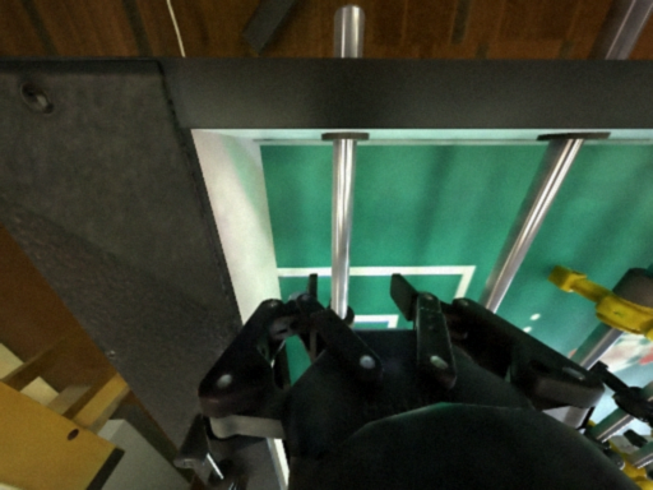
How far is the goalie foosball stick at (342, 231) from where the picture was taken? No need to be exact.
About 14 centimetres.
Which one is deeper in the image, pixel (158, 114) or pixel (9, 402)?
Pixel (9, 402).
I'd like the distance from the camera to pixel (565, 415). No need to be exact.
About 7 centimetres.
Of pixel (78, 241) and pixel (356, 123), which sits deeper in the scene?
Pixel (78, 241).
